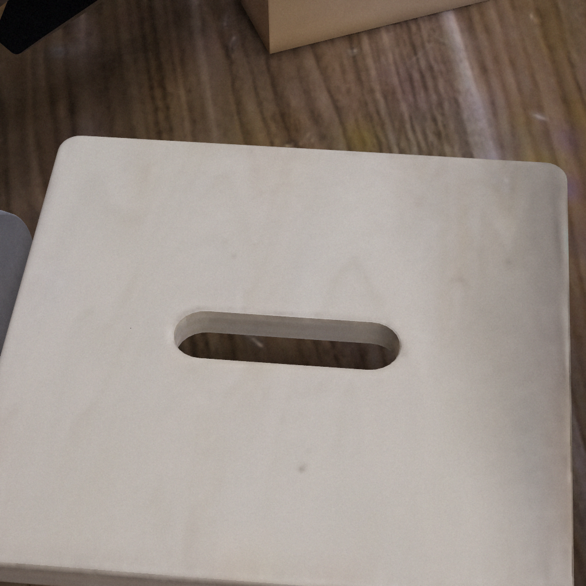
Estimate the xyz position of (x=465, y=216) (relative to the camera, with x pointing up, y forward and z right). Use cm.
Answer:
(2.2, 47.1, 4.9)

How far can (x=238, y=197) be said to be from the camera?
47.7 cm

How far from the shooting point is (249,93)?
67.5 cm

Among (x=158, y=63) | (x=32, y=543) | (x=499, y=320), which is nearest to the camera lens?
(x=32, y=543)

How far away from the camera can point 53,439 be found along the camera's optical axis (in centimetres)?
42.0

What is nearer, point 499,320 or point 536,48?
point 499,320

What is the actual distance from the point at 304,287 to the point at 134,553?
9.4cm

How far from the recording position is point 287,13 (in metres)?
0.679

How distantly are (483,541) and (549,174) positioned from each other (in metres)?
0.129

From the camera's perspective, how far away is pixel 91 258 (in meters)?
0.462

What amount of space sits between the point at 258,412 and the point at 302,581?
51 millimetres

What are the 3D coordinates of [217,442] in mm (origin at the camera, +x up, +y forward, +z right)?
(-37, 419, -19)

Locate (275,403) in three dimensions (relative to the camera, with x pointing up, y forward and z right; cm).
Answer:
(-2.8, 42.7, -0.4)

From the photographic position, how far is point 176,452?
0.417m

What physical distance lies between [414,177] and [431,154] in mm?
171

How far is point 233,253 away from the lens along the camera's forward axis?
0.463m

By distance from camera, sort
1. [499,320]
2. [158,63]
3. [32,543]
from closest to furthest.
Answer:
1. [32,543]
2. [499,320]
3. [158,63]

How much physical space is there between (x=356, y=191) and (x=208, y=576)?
13.4cm

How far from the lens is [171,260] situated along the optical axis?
1.512 ft

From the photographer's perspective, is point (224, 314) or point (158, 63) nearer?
point (224, 314)

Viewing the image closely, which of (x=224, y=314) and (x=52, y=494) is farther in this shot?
(x=224, y=314)

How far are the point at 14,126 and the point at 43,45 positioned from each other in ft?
0.166

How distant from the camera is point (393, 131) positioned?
65.9 cm
